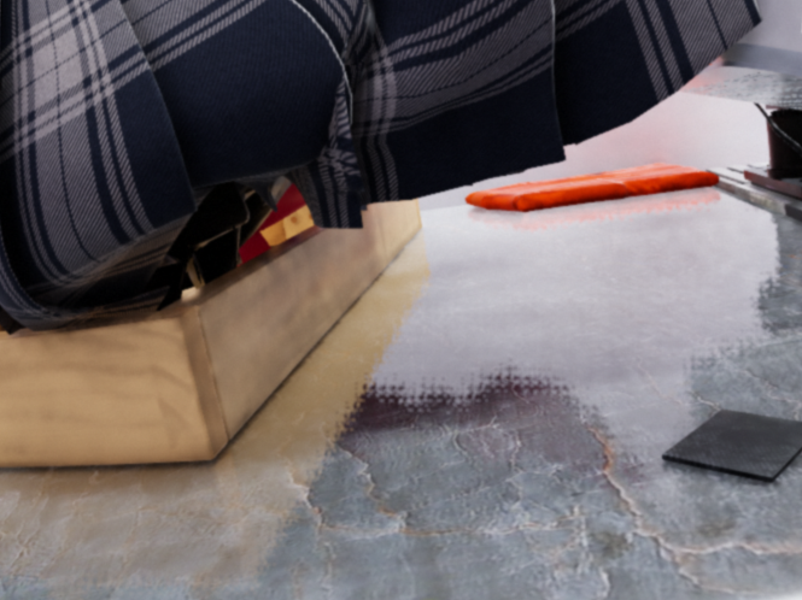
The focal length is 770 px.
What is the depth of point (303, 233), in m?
0.44
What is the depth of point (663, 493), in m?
0.20
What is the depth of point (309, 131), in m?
0.22
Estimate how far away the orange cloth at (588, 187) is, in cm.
89.1
